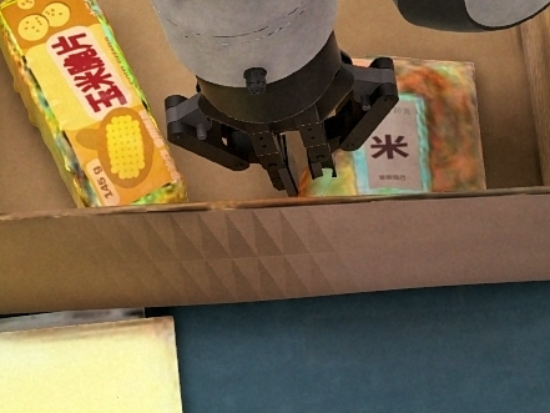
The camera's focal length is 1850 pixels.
In camera coordinates, the yellow snack pack at (97, 114) has a depth of 107.0 cm.
Measured from the camera, point (327, 287) is 106.0 cm away.
The distance of the yellow snack pack at (97, 114) from point (327, 287) is about 16.6 cm.
